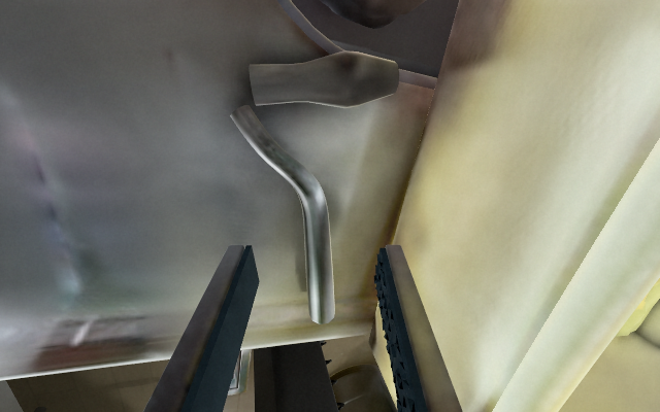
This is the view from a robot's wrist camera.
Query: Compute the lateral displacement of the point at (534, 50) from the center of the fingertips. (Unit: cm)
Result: 6.9 cm to the right, approximately.
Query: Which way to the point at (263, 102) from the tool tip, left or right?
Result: Left, that's it.
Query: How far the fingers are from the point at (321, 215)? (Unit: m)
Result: 0.019 m in a straight line.
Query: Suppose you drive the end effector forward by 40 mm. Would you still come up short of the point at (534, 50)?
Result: No.
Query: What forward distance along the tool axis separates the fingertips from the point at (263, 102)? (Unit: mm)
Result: About 28 mm along the axis.
